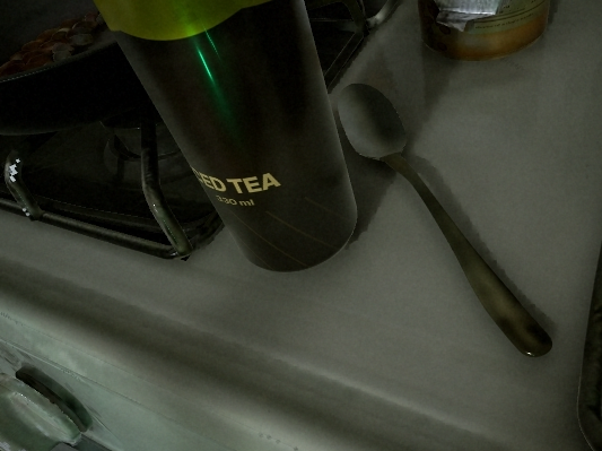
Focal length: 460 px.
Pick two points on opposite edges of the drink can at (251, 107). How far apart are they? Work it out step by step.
Physical span ≈ 5.3 cm
Opposite edges: (180, 149), (320, 67)
Span in the image = √((320 − 180)² + (149 − 67)²) = 162 px
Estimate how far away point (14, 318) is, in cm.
20.0
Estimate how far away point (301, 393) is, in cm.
15.7
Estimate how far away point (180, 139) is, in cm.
14.9
